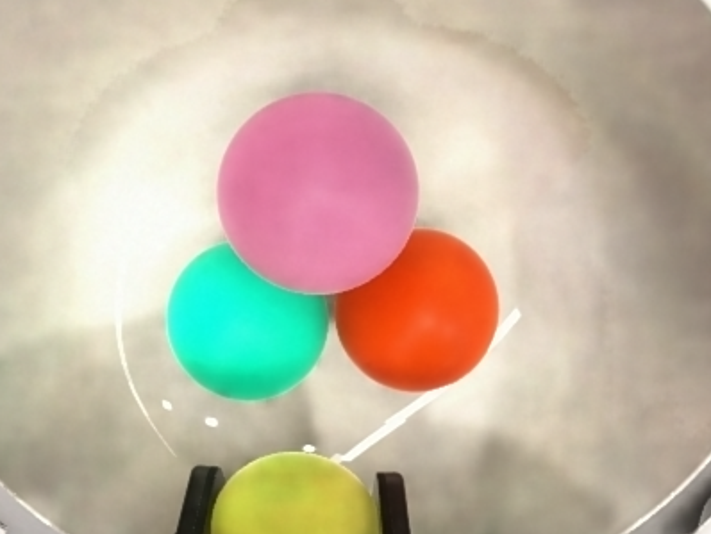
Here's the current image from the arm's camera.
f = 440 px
Input: What's the forward offset of the red ball seen at (413, 300) from the fingertips along the tool axis in inches? Answer in JSON.
Output: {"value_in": 0.4}
Input: How far should the fingers shift up or down, in the wrist frame, to be in line with the red ball seen at (413, 300) in inches? Answer in JSON. Use signs: + is up.
Output: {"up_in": 2.1}
Input: what sideways move puts the gripper in line with the red ball seen at (413, 300) in inches? Answer in JSON. Count right as positive.
Output: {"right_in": 1.0}
